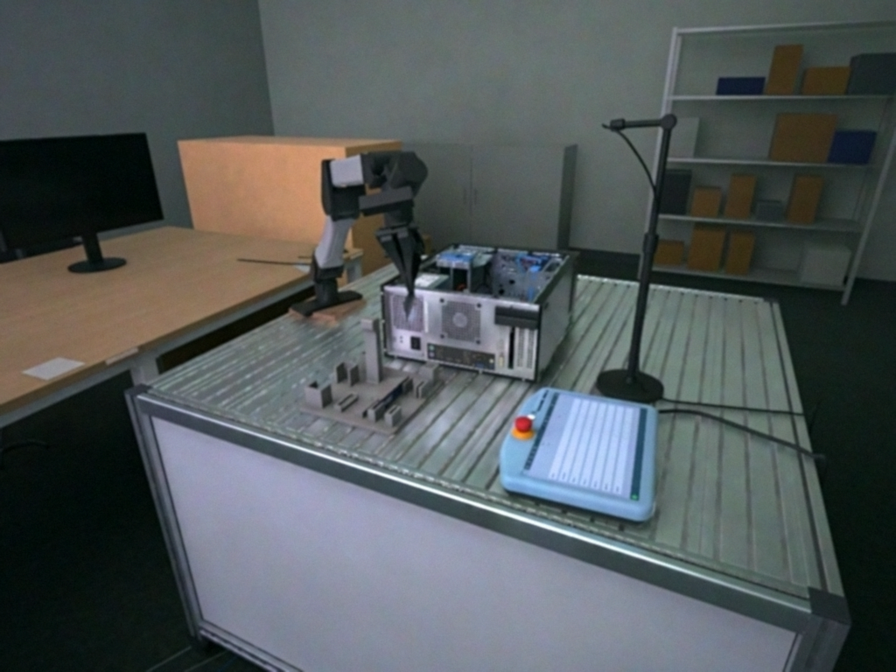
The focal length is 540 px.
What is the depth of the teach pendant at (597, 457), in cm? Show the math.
Real size: about 22.9 cm
Edges: (503, 442), (656, 468)
Size in pixels = sqrt((656 - 503)^2 + (468 - 442)^2) = 155 px
Depth = focal length * real size / size in pixels = 540 * 22.9 / 155 = 79.8 cm
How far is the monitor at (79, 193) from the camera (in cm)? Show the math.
Real size: about 49.5 cm
Edges: (77, 135), (84, 272)
Size in pixels = sqrt((84 - 77)^2 + (272 - 135)^2) = 137 px
Depth = focal length * real size / size in pixels = 540 * 49.5 / 137 = 195.1 cm
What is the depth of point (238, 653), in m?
1.307
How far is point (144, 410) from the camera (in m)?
1.096
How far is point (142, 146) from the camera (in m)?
2.157
